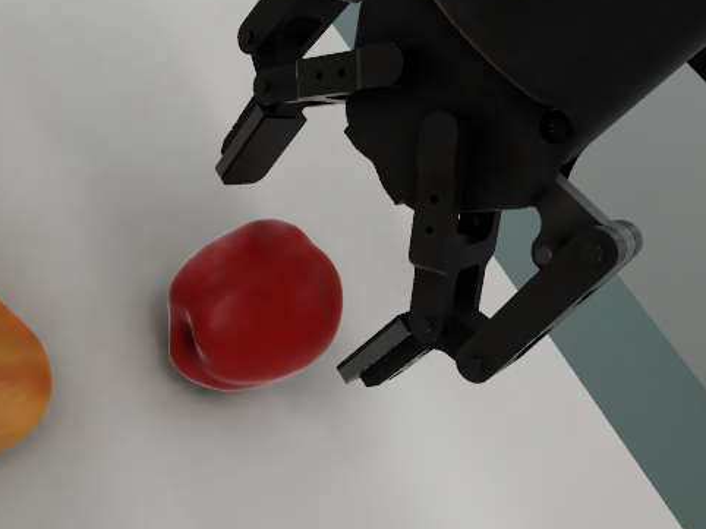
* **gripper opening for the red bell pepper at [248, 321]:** 6.7 centimeters
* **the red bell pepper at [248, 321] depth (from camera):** 21.1 centimeters
